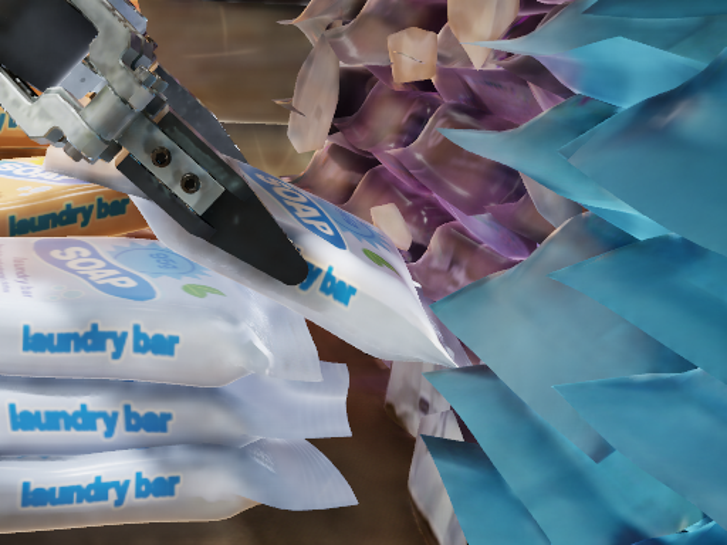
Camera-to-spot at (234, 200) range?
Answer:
0.338 m.
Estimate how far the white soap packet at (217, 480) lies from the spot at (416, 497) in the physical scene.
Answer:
0.065 m.
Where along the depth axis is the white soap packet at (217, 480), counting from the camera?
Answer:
0.369 m.
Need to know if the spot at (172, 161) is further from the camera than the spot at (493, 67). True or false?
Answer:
False.
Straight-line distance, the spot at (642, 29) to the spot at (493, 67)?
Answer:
0.143 m.
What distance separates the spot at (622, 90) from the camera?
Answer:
0.268 m.
